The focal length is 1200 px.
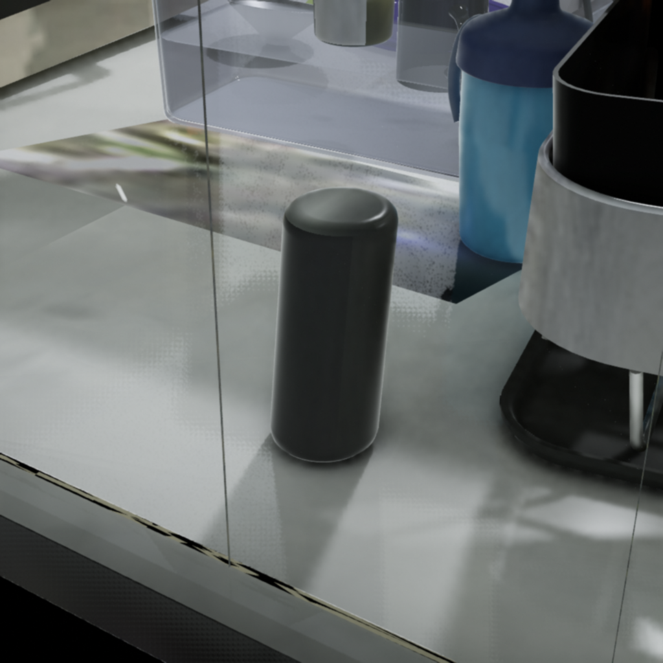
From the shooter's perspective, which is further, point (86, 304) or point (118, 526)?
point (86, 304)

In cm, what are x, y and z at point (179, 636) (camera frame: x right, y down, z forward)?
(-5.7, 11.4, 45.1)

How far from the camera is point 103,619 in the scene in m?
0.48

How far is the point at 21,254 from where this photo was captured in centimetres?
69.4

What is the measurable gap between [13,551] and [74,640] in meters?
0.12

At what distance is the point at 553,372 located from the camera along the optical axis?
1.874 ft

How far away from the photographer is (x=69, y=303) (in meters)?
0.64

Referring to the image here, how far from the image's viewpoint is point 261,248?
700mm

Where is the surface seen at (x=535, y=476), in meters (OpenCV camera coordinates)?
(0.086, 0.061, 0.510)

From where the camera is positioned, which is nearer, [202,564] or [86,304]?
[202,564]

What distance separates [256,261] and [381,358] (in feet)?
0.66

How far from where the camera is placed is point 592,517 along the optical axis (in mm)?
486

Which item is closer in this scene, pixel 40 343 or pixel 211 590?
pixel 211 590

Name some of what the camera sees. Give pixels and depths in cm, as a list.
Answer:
- dark grey tumbler (320, 364): 48.8 cm

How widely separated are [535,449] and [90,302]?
25.9 cm

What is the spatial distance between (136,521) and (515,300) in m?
0.26

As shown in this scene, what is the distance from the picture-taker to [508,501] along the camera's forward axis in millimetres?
495

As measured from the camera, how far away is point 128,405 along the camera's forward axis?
556 millimetres
